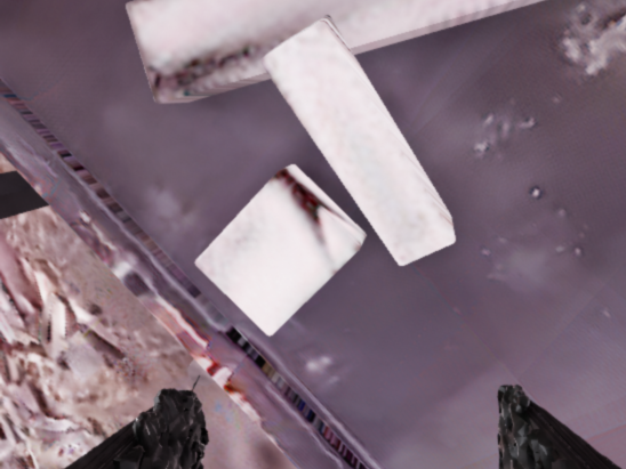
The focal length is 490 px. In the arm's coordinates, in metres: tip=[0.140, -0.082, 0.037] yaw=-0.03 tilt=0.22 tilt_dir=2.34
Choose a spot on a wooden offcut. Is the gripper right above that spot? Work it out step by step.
Wooden offcut: pixel (399, 213)
Going straight down, the gripper lands at: (403, 223)
Offset right in the picture: about -0.001 m
Offset up in the picture: about 0.005 m
Picture right, in the arm's axes = (cos(yaw), sin(yaw)) = (cos(-0.03), sin(-0.03)) = (1.000, -0.030)
Picture up, in the arm's axes = (-sin(yaw), cos(yaw)) = (0.030, 1.000)
Move = offset right * picture right + offset up * picture up = -0.001 * (1.000, -0.030) + 0.005 * (0.030, 1.000) = (-0.001, 0.005) m
Goal = tip + move = (0.140, -0.082) + (-0.001, 0.005) = (0.139, -0.077) m
Distance to move = sqrt((-0.001)^2 + 0.005^2) = 0.005 m
Lined up (within 0.02 m)? 0.005 < 0.02, so yes
